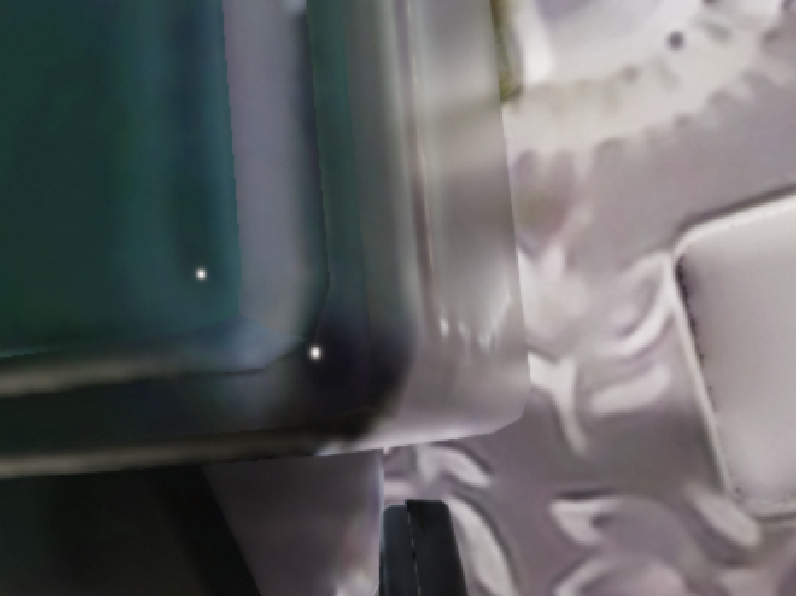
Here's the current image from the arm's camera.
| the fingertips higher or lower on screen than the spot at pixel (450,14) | lower |
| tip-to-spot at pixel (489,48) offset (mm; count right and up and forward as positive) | 27, 71, 113 |
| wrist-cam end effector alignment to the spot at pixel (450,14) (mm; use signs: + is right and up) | 8, 79 |
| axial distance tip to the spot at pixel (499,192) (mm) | 83 |
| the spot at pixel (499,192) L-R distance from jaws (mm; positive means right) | 27 |
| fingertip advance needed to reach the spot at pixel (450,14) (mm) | 50 |
